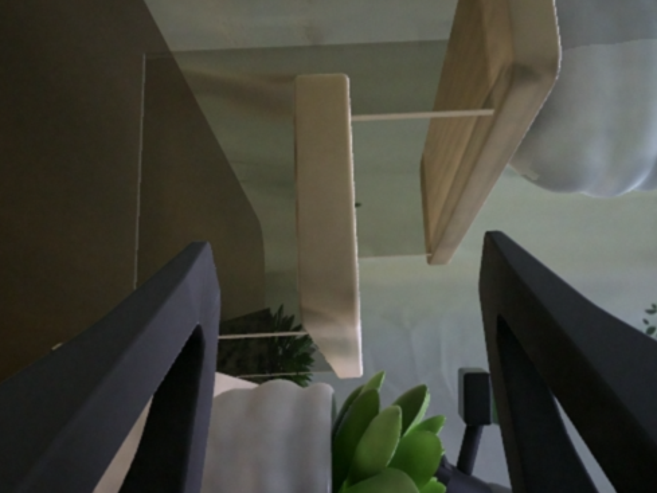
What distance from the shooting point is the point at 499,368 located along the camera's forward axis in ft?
0.354

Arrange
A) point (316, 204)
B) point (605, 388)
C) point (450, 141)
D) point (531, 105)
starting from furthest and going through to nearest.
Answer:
point (450, 141)
point (531, 105)
point (316, 204)
point (605, 388)

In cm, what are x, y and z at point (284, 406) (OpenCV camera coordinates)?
(-1.0, 3.6, 15.2)

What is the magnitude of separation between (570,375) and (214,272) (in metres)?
0.066

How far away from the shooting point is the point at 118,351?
3.08 inches

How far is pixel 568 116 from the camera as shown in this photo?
0.533 ft

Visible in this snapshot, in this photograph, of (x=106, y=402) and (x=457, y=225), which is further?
(x=457, y=225)

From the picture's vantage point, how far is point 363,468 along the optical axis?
0.144m

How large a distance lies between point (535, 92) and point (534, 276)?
6.4 cm

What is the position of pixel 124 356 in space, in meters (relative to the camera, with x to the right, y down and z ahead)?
(-0.023, 0.012, 0.078)

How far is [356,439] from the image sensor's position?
0.492 feet

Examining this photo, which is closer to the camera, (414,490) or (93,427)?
(93,427)

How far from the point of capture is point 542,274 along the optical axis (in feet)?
0.306

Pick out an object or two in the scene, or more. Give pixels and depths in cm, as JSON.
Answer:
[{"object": "dark green succulent", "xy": [645, 124], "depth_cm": 15.9}]

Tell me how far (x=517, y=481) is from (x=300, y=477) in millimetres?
52

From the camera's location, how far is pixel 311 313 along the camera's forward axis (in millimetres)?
125

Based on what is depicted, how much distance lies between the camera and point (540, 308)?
8.4 centimetres

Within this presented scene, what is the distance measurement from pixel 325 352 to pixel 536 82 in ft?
0.286
